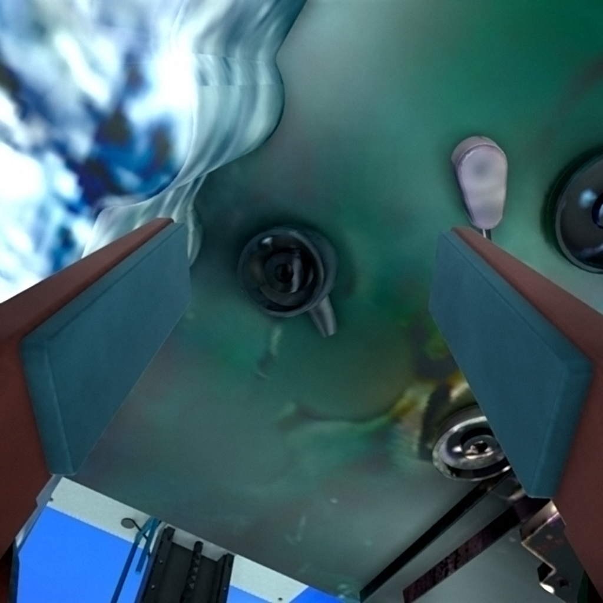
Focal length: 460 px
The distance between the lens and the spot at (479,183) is 21.1cm.
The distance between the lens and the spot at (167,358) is 27.7cm.
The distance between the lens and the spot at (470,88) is 20.3cm.
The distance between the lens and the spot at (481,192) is 21.3cm.
